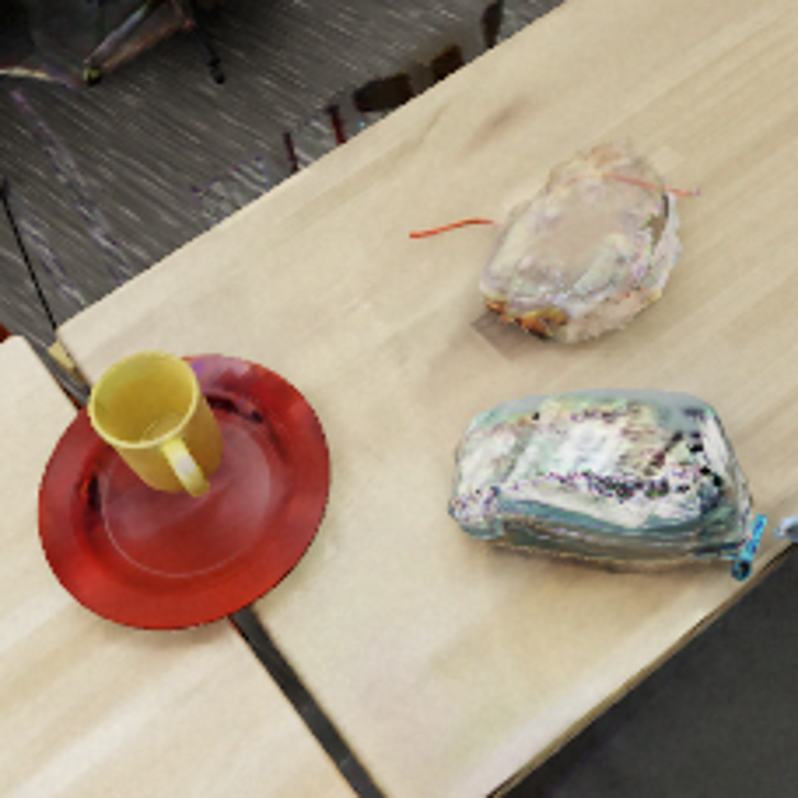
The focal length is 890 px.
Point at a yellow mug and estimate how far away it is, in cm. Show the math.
Position in the image: (152, 400)
Opposite edges: (112, 364), (213, 475)
Size in pixels = sqrt((213 - 112)^2 + (475 - 364)^2) = 150 px
Real size: about 12.6 cm
Depth = focal length * real size / size in pixels = 890 * 12.6 / 150 = 74.8 cm
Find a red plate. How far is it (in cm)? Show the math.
Position in the image: (138, 554)
Opposite edges: (48, 563), (324, 430)
Size in pixels = sqrt((324 - 48)^2 + (563 - 430)^2) = 306 px
Real size: about 25.8 cm
Depth = focal length * real size / size in pixels = 890 * 25.8 / 306 = 75.0 cm
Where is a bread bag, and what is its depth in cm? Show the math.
Position in the image: (670, 495)
Opposite edges: (455, 450), (748, 491)
Size in pixels = sqrt((748 - 455)^2 + (491 - 450)^2) = 296 px
Real size: about 21.6 cm
Depth = focal length * real size / size in pixels = 890 * 21.6 / 296 = 64.9 cm
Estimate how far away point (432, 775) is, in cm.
65.6
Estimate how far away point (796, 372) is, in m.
0.76
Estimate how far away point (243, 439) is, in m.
0.80
